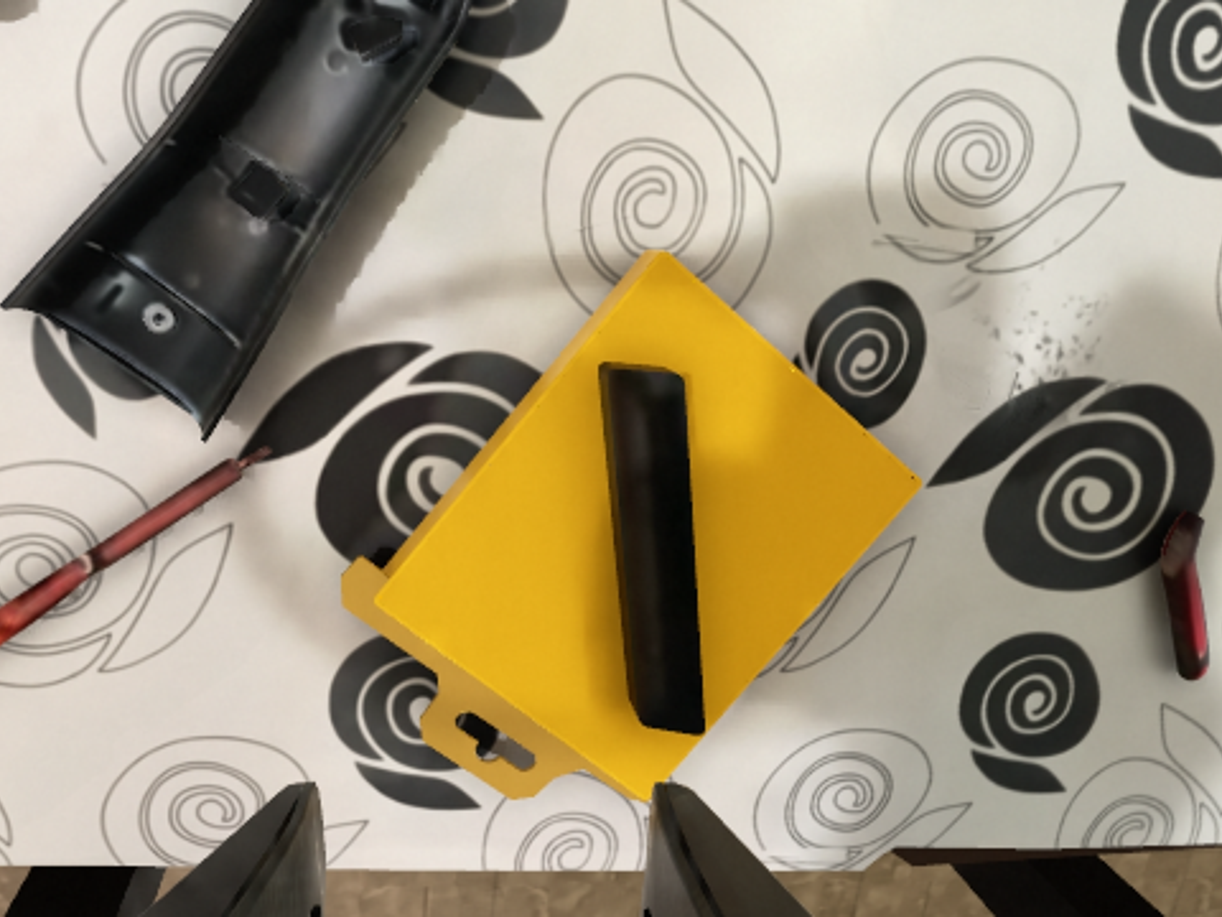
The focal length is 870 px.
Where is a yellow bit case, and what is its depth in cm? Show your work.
Position in the image: (762, 454)
Edges: (438, 751), (788, 360)
Size in the image = sqrt((788 - 438)^2 + (751 - 360)^2) = 525 px
Actual size ≈ 14.6 cm
Distance = focal length * actual size / size in the image = 870 * 14.6 / 525 = 24.2 cm
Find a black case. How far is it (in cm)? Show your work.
Position in the image: (663, 531)
Edges: (613, 552), (694, 544)
Size in the image = sqrt((694 - 613)^2 + (552 - 544)^2) = 81 px
Actual size ≈ 2.1 cm
Distance = focal length * actual size / size in the image = 870 * 2.1 / 81 = 22.6 cm
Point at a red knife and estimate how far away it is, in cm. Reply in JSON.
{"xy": [1187, 655], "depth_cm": 28.2}
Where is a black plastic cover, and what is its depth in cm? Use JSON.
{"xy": [176, 299], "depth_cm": 21.5}
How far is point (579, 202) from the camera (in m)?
0.228
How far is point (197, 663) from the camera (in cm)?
24.8
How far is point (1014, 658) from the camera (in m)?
0.283
